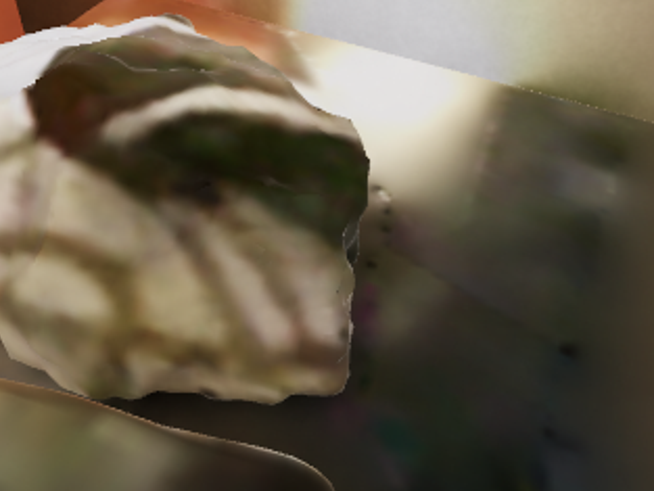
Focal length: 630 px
(1) At what distance from the camera does the plastic bag near <80, 220> appear?
Solution: 4.0 inches
(2) Depth of the spot at pixel <531, 197> from the viewer?
Solution: 6.3 inches
(3) Give me the direct distance from the plastic bag near <80, 220> to the spot at pixel <247, 128>.
Solution: 1.3 inches
(4) Is the spot at pixel <247, 128> more distant from the camera than 8 inches? Yes or no?
Solution: no
